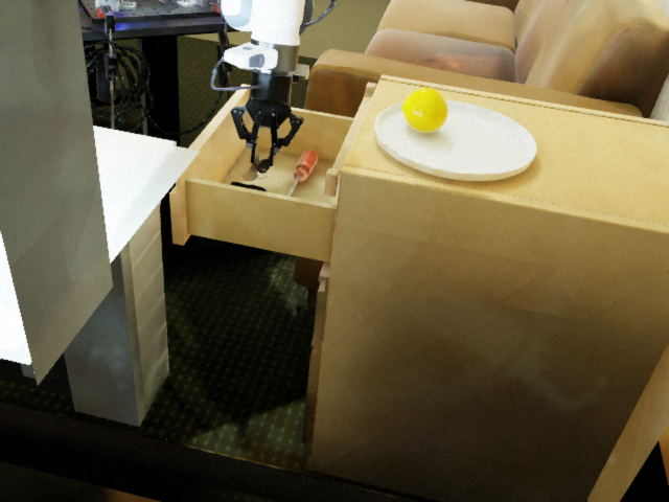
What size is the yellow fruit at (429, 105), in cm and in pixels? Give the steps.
Physical size ≈ 7.3 cm
Opposite edges: (409, 126), (442, 94)
Apparent size = sqrt((442 - 409)^2 + (126 - 94)^2) = 46 px
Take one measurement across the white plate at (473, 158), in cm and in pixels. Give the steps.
Physical size ≈ 26.6 cm
Opposite edges: (374, 126), (536, 153)
Apparent size = sqrt((536 - 374)^2 + (153 - 126)^2) = 164 px
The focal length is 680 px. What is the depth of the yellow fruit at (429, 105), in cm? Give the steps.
Distance from the camera = focal length * physical size / apparent size = 680 * 7.3 / 46 = 107.9 cm
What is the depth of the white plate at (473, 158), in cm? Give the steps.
Distance from the camera = focal length * physical size / apparent size = 680 * 26.6 / 164 = 110.3 cm
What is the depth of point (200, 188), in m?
1.13
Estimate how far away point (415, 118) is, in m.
1.11
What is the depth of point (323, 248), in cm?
114.6
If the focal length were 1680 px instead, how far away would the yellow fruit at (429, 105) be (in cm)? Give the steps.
Distance from the camera = focal length * physical size / apparent size = 1680 * 7.3 / 46 = 266.6 cm
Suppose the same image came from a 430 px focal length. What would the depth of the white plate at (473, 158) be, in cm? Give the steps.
Distance from the camera = focal length * physical size / apparent size = 430 * 26.6 / 164 = 69.7 cm
